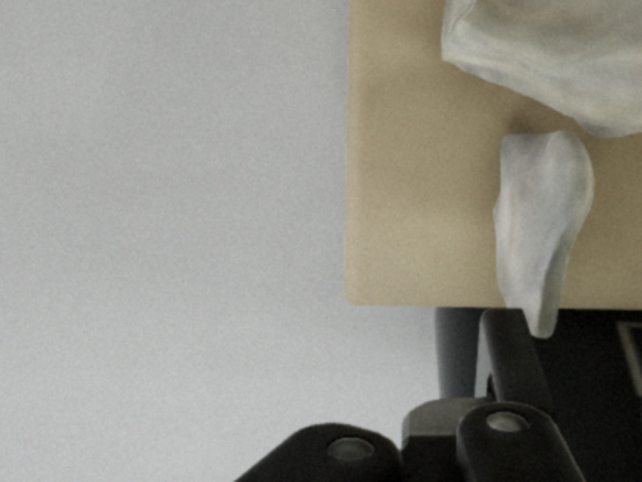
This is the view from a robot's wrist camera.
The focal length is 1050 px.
> Tell me how far into the scene the spot at pixel (621, 219) sits, measured from the camera. (Unit: metres)
Roughly 0.210 meters.
> Need depth of the spot at pixel (575, 286) from the camera. (Unit: metres)
Roughly 0.220 meters.
> Can you measure the spot at pixel (583, 23) to the spot at pixel (253, 128)? (Unit: metres)
Roughly 0.122 meters.
> I need to know which is nearer the camera, the spot at pixel (253, 128) or the spot at pixel (583, 23).
The spot at pixel (583, 23).
> Can you tell how far the spot at pixel (381, 29) is from the camera? (Unit: metres)
Roughly 0.189 meters.
> What's the distance from my viewpoint to the spot at pixel (70, 158)? (Unit: metres)
Roughly 0.278 meters.
> From the camera, how far is the spot at pixel (11, 95)? (Unit: metres)
Roughly 0.268 meters.
> Quick check: how far is the spot at pixel (381, 29) from the spot at pixel (70, 158)? (Unit: metres)
Roughly 0.118 meters.
